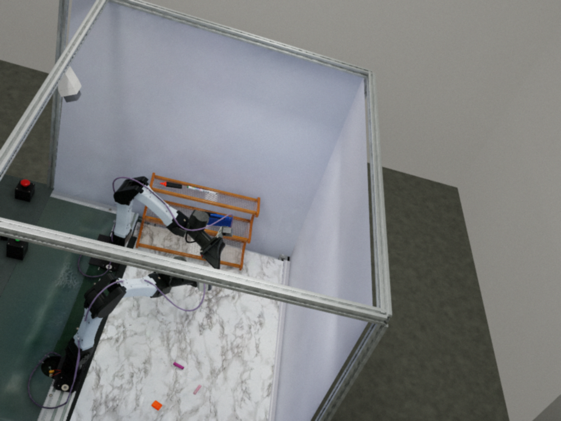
Does the brown wooden shelf rack at (x=232, y=248) lie farther from the camera than pixel (x=303, y=315)? Answer in JSON.
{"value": true}

From the camera, how far is the stop button at (x=24, y=191), in meters? Answer in JSON.
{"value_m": 2.96}

Which is closest to the camera between pixel (x=238, y=170) and pixel (x=276, y=41)? Answer in JSON.
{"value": "pixel (x=276, y=41)"}

Please report the distance between the lens and pixel (x=321, y=177). (in meters) Answer in JSON.
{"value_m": 2.94}

For this image, determine the depth of pixel (x=126, y=164). (in meters) Answer in JSON.
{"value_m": 2.99}

How far apart, point to point, are the stop button at (x=24, y=191) and the brown wooden shelf rack at (x=232, y=248), in meters? Answer in JSON.
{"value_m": 0.96}

How far is pixel (x=158, y=215) from me, looking through this camera, in meters? Answer in JSON.
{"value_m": 2.67}

